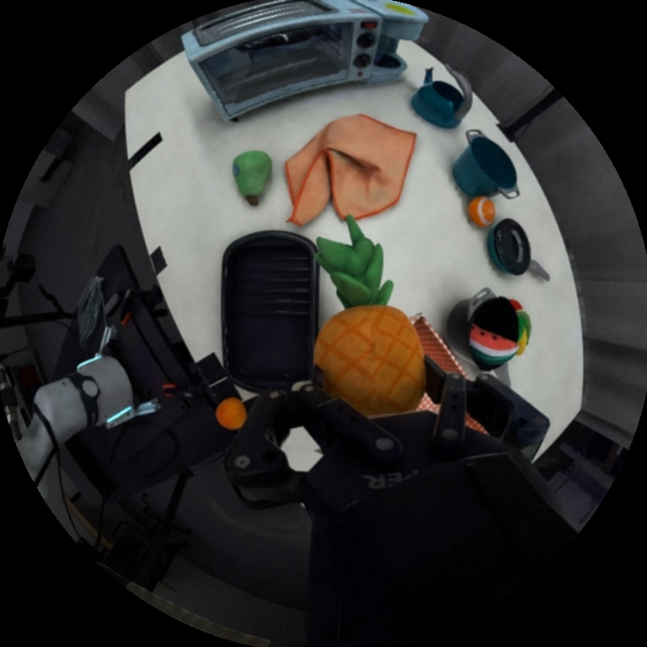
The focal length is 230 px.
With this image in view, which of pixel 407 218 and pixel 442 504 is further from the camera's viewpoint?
pixel 407 218

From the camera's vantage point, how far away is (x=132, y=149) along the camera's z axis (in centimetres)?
31.5

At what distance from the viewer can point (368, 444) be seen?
0.07m

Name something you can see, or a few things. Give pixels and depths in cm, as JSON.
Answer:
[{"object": "light blue toaster oven", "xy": [286, 69], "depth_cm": 21.2}, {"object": "pineapple plush toy", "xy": [364, 365], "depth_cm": 13.0}, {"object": "orange slice toy", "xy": [485, 218], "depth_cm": 30.6}, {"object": "teal kettle", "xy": [447, 101], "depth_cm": 24.3}, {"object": "green plush toy", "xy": [258, 169], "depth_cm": 28.9}, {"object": "orange cloth", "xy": [365, 173], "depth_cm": 31.8}]

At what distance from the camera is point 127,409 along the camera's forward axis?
36.3 centimetres

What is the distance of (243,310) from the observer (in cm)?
35.8

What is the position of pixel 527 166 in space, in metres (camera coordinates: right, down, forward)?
(0.533, -0.410, 0.316)

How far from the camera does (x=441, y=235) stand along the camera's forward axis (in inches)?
13.58

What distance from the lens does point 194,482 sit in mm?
1297

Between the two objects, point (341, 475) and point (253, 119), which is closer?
point (341, 475)

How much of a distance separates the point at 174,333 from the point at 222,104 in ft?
4.09

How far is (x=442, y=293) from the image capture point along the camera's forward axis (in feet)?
1.17

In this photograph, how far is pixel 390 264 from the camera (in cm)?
35.1

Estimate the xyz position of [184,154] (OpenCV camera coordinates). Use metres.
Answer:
(-0.296, -0.358, 0.324)

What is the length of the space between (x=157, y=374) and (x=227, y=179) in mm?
432

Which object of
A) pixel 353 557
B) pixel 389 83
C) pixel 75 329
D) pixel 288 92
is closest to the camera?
pixel 353 557

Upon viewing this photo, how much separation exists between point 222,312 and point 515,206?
637mm

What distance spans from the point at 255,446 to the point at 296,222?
314 mm
